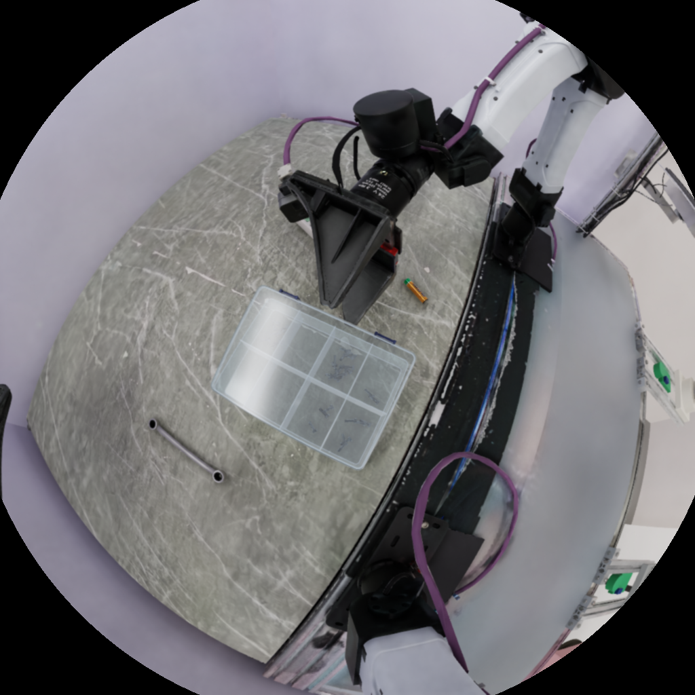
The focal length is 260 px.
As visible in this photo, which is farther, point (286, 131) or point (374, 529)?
point (286, 131)

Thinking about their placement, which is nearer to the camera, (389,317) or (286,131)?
(389,317)

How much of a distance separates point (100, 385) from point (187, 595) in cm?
35.6

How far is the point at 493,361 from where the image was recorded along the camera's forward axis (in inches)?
13.01

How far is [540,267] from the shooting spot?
391mm

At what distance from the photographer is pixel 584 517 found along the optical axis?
244 millimetres

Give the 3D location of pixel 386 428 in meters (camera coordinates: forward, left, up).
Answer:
(0.298, -0.047, -0.097)

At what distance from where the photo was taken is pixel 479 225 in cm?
42.6

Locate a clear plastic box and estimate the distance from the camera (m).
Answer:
[307,368], 0.265 m

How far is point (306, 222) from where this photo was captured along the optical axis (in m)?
0.378

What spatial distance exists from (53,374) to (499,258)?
90.4 centimetres

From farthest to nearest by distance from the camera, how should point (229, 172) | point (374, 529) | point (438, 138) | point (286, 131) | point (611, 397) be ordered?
point (286, 131) → point (229, 172) → point (611, 397) → point (374, 529) → point (438, 138)

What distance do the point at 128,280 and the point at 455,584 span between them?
71.7 centimetres

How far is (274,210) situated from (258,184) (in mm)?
109

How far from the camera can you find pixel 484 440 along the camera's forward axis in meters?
0.288

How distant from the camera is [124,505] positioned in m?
0.233

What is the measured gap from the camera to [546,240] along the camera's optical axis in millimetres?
423

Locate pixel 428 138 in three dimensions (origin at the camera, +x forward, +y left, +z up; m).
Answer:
(0.188, -0.079, 0.205)
